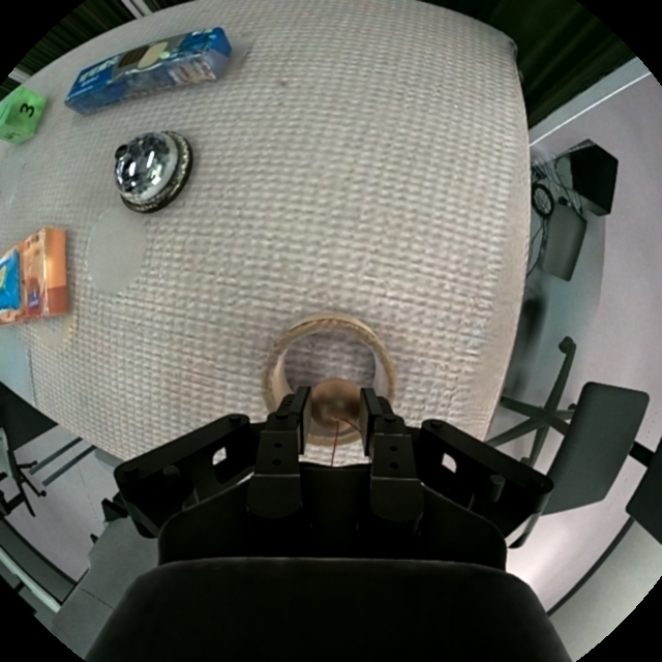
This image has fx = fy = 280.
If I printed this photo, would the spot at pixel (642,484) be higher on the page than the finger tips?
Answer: No.
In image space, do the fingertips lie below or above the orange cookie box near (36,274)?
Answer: In the camera image, the fingertips are below the orange cookie box near (36,274).
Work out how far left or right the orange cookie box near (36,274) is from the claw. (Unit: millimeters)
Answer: From here, 325 mm left.
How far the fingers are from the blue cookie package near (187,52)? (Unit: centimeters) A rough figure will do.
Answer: 33 cm in a straight line.
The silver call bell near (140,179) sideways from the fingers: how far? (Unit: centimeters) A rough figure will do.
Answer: Should be 16 cm left.
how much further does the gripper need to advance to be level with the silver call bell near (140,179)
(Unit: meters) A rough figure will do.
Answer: 0.05 m along the approach axis.
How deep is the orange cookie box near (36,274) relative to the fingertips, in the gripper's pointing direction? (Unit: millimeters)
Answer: 46 mm ahead.
